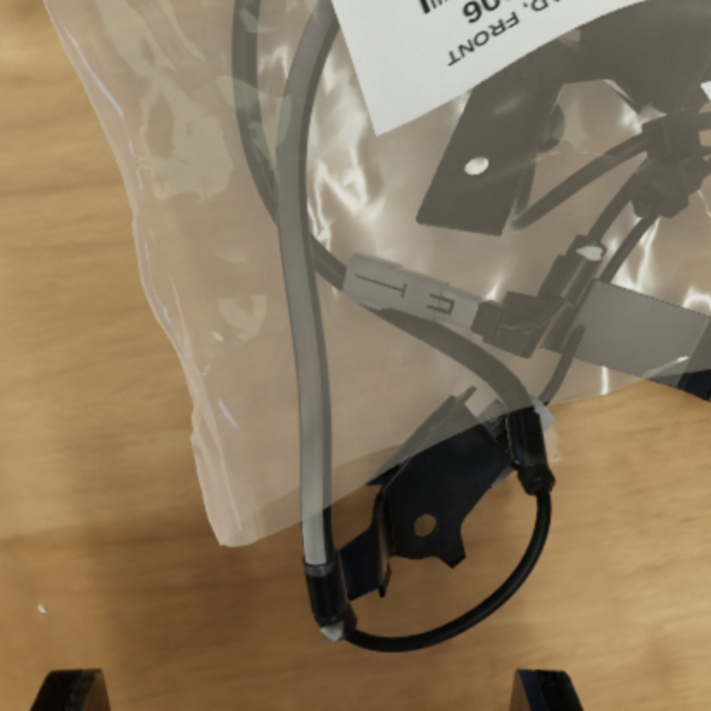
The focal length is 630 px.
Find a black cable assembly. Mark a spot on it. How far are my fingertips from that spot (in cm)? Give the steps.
Where the fingertips would meet: at (311, 694), depth ≈ 9.3 cm
Black cable assembly: at (447, 475), depth ≈ 17.7 cm
Ahead = object depth - fingertip depth = 17.7 - 9.3 = 8.4 cm
Right of the fingertips ≈ 3.4 cm
Down from the fingertips ≈ -1.7 cm
Distance = √(ahead² + right² + down²) = √(8.4² + 3.4² + (-1.7)²) = 9.2 cm
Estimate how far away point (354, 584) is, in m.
0.162
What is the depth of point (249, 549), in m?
0.224
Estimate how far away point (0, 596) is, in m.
0.226
